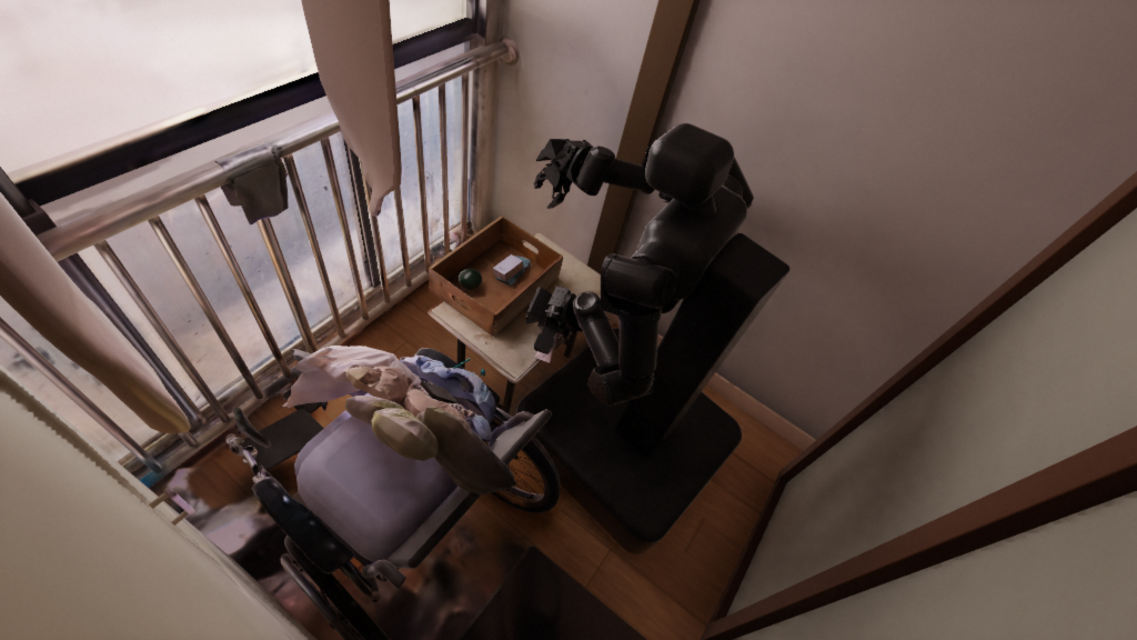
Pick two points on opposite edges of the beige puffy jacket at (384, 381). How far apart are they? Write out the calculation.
True span ≈ 13.0 cm
Endpoints: (352, 368), (409, 392)
Span in pixels = √((409 - 352)² + (392 - 368)²) = 62 px
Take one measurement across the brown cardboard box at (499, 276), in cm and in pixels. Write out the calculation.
True span ≈ 29.0 cm
Endpoints: (466, 240), (526, 306)
Span in pixels = √((526 - 466)² + (306 - 240)²) = 89 px
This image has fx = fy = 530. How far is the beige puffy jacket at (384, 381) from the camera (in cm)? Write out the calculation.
Depth = focal length · true span / span in pixels = 530 · 13.0 / 62 = 111.1 cm
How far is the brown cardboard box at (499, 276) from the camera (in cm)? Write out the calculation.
Depth = focal length · true span / span in pixels = 530 · 29.0 / 89 = 172.7 cm
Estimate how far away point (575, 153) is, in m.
1.553
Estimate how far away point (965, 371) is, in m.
1.193
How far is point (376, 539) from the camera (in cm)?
105.6
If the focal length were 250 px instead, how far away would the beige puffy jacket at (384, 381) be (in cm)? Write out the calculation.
Depth = focal length · true span / span in pixels = 250 · 13.0 / 62 = 52.4 cm
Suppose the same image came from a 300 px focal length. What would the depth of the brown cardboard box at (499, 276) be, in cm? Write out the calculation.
Depth = focal length · true span / span in pixels = 300 · 29.0 / 89 = 97.8 cm
